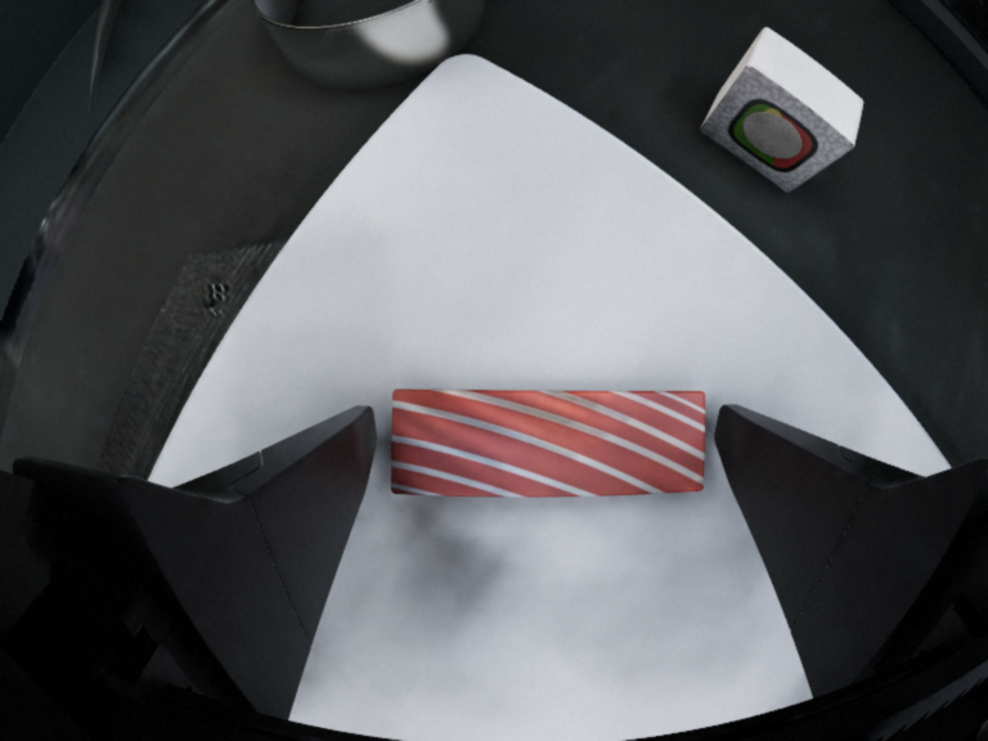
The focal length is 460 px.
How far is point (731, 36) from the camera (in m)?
0.125
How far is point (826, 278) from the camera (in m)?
0.121
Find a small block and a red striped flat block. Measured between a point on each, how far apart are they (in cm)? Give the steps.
Small block: pixel (775, 108), depth ≈ 9.4 cm
Red striped flat block: pixel (429, 432), depth ≈ 10.4 cm
Offset in the image plane ≈ 12.3 cm
Depth offset = 10.4 - 9.4 = 1.0 cm
Distance = √(offset in the image plane² + depth offset²) = √(12.3² + 1.0²) = 12.3 cm
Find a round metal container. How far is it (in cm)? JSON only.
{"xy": [390, 34], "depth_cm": 10.3}
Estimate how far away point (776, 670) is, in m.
0.110
